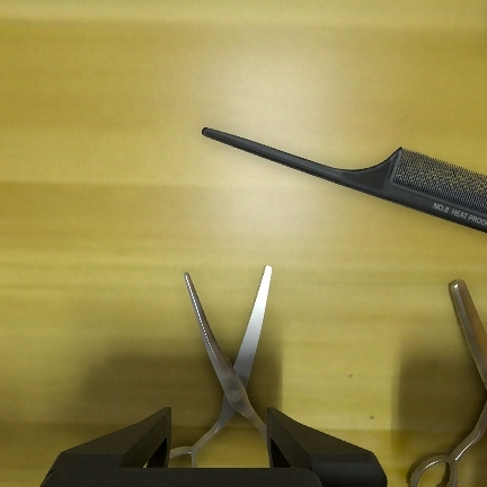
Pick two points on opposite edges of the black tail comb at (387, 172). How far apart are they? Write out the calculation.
Actual size ≈ 2.5 cm
Endpoints: (379, 198), (395, 151)
Apparent size = √((395 - 379)² + (198 - 151)²) = 50 px
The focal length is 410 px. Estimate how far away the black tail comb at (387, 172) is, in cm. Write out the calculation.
Depth = focal length × actual size / apparent size = 410 × 2.5 / 50 = 20.5 cm
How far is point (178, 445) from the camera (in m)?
0.24
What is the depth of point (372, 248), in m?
0.22
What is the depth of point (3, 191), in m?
0.22
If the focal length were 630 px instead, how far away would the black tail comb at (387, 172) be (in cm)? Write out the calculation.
Depth = focal length × actual size / apparent size = 630 × 2.5 / 50 = 31.5 cm
